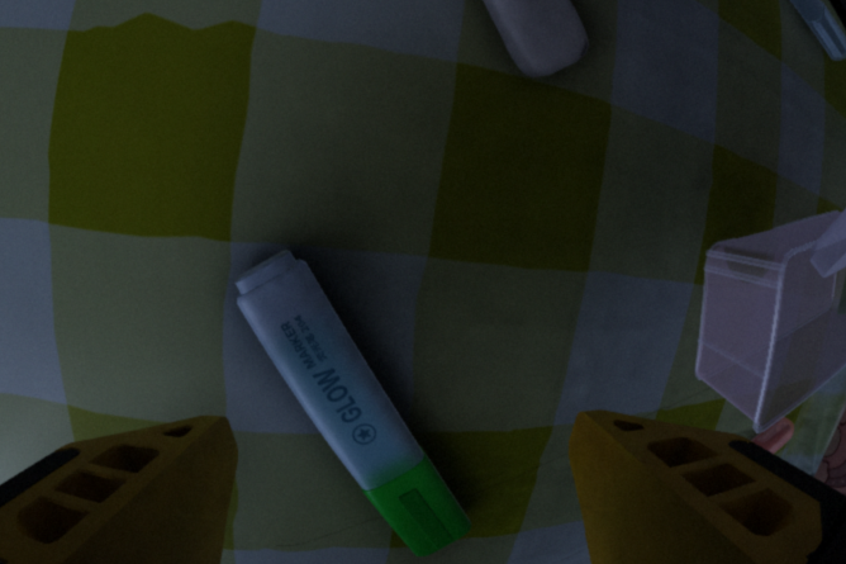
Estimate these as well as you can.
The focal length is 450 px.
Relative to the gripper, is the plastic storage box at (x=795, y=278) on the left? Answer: No
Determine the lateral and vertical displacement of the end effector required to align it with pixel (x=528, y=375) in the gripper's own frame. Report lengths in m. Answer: Right 0.042 m; down 0.018 m
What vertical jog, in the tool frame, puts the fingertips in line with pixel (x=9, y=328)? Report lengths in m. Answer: Up 0.015 m
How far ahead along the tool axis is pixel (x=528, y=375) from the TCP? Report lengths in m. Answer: 0.042 m
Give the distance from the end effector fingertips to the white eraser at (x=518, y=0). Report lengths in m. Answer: 0.115 m
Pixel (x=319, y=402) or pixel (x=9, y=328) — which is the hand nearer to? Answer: Pixel (x=319, y=402)
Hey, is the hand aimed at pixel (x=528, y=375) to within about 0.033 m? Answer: No
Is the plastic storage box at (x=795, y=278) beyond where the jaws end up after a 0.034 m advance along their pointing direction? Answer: Yes
